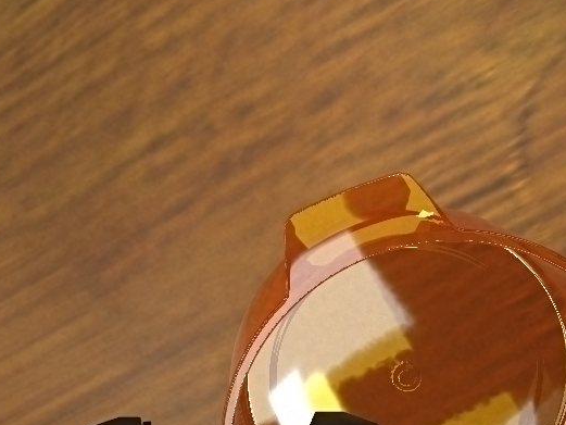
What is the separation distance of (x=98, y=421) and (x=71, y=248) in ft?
0.135

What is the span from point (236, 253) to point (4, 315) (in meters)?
0.054

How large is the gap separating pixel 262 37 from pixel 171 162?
0.111 feet

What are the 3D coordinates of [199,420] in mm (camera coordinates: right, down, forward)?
(-19, 48, 211)

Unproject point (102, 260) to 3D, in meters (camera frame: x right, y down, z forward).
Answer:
(-0.040, 0.011, 0.203)

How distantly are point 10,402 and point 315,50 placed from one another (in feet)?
0.348

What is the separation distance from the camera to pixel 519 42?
199 millimetres

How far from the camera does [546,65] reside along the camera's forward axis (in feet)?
0.657

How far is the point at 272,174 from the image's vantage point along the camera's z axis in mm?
201

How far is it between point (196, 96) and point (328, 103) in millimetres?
29

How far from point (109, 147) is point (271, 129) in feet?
0.117

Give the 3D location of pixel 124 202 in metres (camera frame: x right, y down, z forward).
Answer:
(-0.035, -0.002, 0.201)

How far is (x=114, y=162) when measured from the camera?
0.653 ft

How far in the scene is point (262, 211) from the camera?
20.3 centimetres

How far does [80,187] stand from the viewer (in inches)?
7.86

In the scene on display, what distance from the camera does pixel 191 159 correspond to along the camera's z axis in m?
0.200

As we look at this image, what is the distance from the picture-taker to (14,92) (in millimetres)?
195

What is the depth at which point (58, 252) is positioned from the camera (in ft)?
0.663
